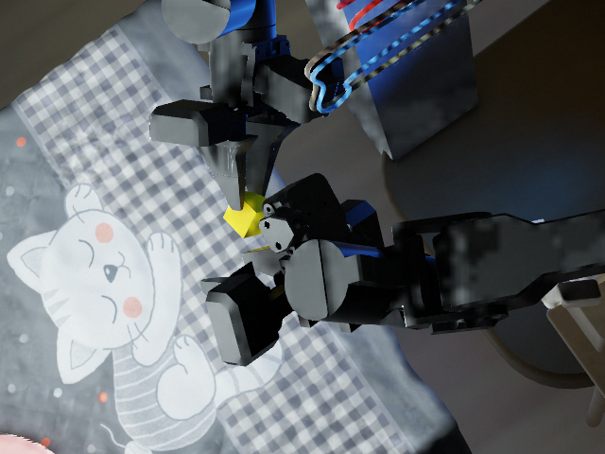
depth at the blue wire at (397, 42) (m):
1.24
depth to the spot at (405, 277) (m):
1.15
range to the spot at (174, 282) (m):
1.55
